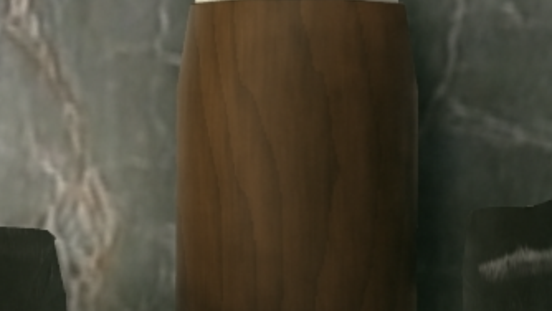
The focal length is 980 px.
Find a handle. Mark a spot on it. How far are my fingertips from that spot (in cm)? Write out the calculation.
Where the fingertips would meet: at (265, 201), depth ≈ 10.4 cm
Handle: at (308, 128), depth ≈ 10.2 cm
Forward = object depth - fingertip depth = 10.2 - 10.4 = -0.2 cm
Right of the fingertips ≈ 0.4 cm
Down from the fingertips ≈ -0.8 cm
Straight-line distance = sqrt(forward^2 + right^2 + down^2) = sqrt((-0.2)^2 + 0.4^2 + (-0.8)^2) = 0.9 cm
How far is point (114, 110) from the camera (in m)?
0.131
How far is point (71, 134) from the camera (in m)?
0.131
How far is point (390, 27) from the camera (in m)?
0.107
